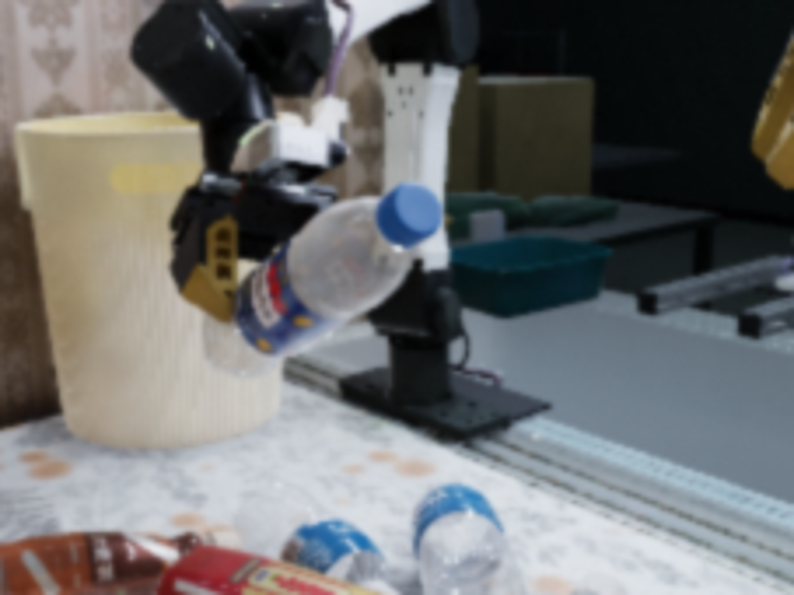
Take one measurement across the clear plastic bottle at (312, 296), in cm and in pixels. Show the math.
True size ≈ 5.7 cm
Endpoints: (274, 252), (338, 325)
Size in the image = sqrt((338 - 274)^2 + (325 - 252)^2) = 97 px
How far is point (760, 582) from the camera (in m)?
0.719
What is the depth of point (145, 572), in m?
0.683
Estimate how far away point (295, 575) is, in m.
0.611
